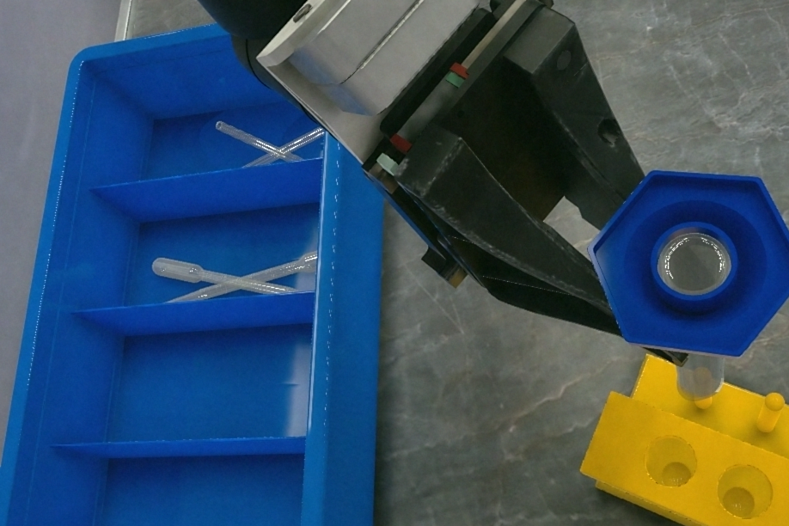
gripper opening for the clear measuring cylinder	0.05 metres.
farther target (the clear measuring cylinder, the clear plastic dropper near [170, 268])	The clear plastic dropper.
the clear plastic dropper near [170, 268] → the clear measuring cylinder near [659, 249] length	0.41 metres.
